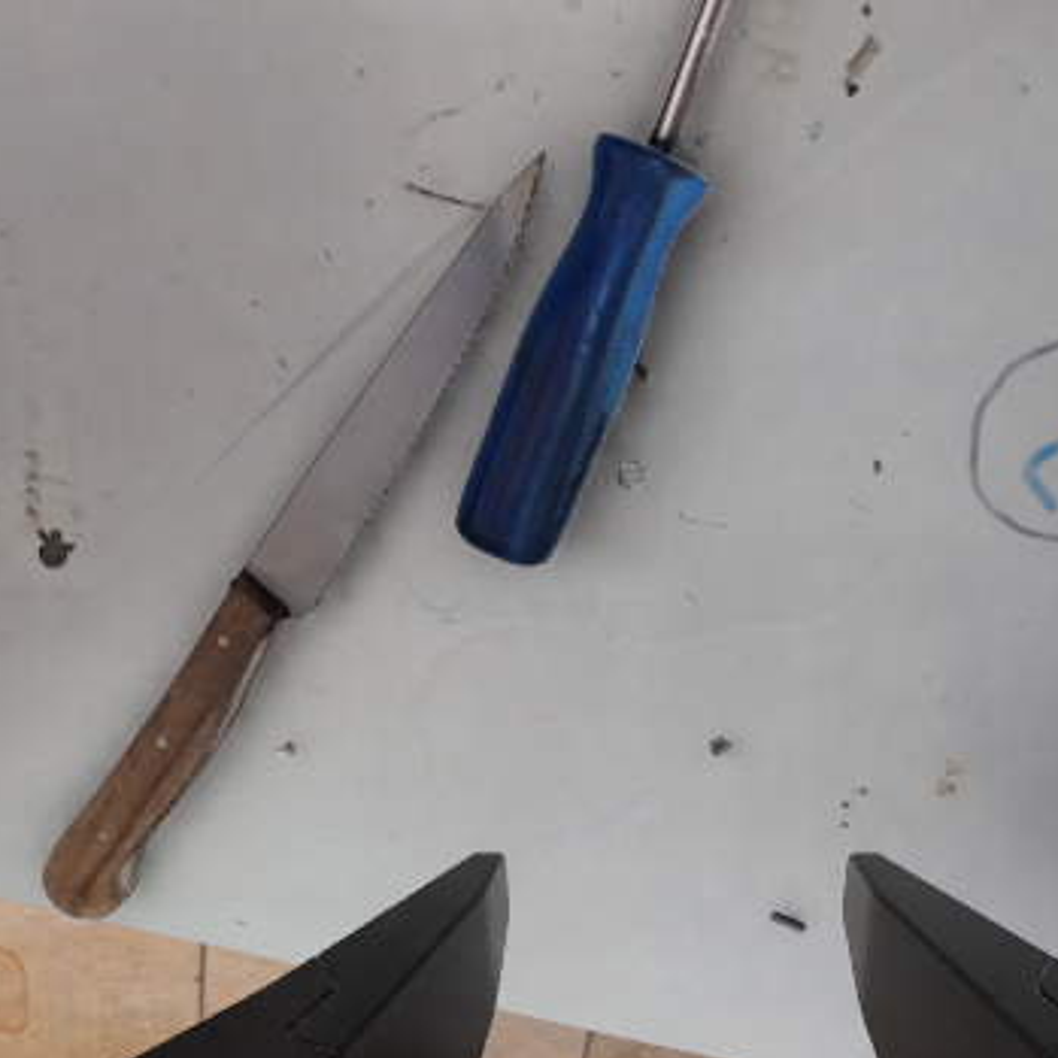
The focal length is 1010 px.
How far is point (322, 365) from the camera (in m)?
0.219
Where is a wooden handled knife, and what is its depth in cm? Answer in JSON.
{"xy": [389, 398], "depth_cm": 21.6}
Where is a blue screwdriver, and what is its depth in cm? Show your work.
Pixel: (562, 371)
Edge pixels: (557, 259), (654, 295)
Apparent span = sqrt((654 - 557)^2 + (295 - 259)^2) = 103 px
Real span ≈ 1.9 cm
Distance from the camera = focal length * real span / apparent span = 1010 * 1.9 / 103 = 18.6 cm
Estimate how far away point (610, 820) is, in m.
0.252
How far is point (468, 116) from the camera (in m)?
0.201
